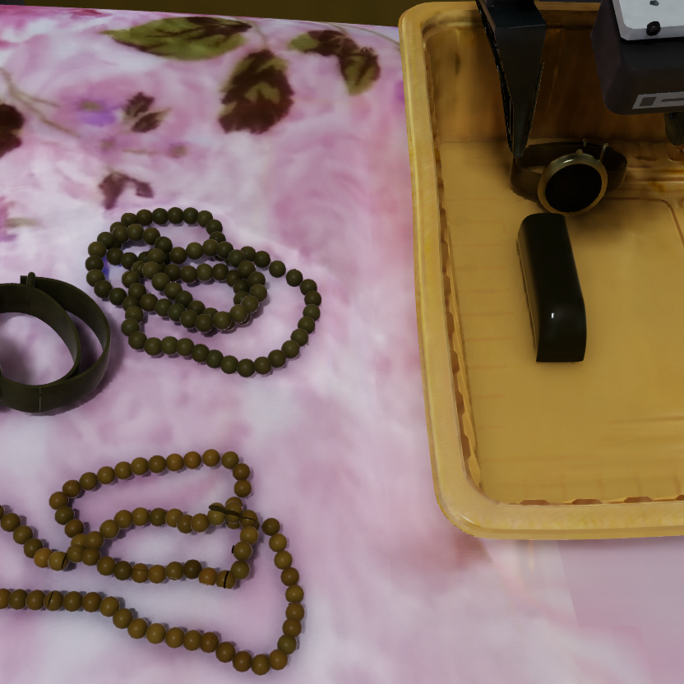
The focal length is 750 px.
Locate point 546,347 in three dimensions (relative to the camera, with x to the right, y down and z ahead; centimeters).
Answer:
(9.3, 0.2, 34.0)

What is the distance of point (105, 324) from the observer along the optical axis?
331mm

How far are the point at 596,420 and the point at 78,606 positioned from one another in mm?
229

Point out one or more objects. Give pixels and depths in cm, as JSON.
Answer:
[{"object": "dark wristwatch", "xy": [35, 298], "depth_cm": 33.5}, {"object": "black curved bar", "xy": [552, 307], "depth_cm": 33.7}, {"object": "brown bead necklace", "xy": [89, 555], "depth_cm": 28.4}, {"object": "gold wristwatch", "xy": [565, 176], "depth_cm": 38.0}, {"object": "dark bead necklace", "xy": [155, 262], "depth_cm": 35.7}]

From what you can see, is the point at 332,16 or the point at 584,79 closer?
the point at 584,79

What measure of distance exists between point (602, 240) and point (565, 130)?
0.250 feet

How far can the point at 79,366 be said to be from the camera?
31.9 centimetres

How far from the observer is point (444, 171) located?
0.412 meters

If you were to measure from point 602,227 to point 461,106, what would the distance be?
0.327ft

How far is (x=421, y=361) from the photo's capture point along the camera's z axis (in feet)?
0.911

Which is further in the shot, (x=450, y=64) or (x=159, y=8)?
(x=159, y=8)

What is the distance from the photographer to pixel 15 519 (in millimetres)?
292

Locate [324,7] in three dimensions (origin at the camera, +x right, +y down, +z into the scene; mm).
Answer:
(-33, -632, 1433)

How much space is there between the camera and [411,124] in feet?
1.112

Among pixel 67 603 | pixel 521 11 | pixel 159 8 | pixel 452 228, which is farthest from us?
pixel 159 8

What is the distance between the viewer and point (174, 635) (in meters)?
0.275

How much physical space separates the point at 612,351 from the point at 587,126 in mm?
145

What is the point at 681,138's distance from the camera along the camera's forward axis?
1.198ft
